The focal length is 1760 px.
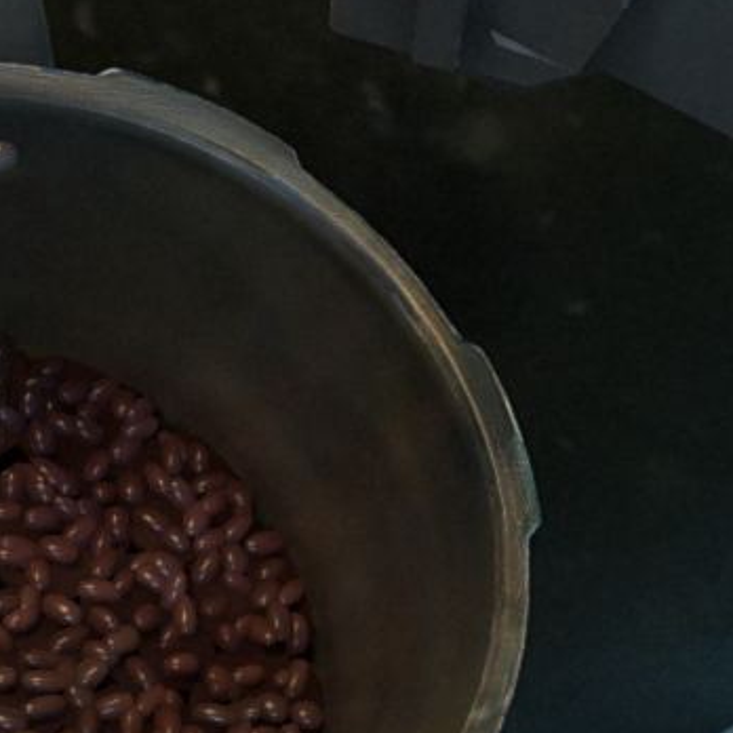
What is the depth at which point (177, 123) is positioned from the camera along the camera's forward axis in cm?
43.5

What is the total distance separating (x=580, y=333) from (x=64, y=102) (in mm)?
333

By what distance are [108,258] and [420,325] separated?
0.095 metres

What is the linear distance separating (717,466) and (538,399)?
0.084 m

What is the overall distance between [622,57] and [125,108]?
15.3 centimetres

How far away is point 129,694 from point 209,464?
7.7 centimetres

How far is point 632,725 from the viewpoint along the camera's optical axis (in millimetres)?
864

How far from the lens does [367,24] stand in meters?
0.321

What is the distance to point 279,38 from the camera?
0.710m

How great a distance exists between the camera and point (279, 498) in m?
0.512

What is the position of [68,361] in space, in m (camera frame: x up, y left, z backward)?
(0.001, 0.086, -0.520)

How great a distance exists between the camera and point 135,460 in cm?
51.2

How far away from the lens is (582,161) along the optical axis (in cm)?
66.1

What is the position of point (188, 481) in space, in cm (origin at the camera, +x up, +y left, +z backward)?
(-3.3, 5.2, -51.6)

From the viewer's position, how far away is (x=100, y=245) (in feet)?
1.562

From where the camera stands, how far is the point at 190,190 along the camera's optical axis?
1.484 feet

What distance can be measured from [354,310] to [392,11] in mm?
144

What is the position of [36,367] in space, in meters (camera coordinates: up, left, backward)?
(-0.001, 0.095, -0.515)
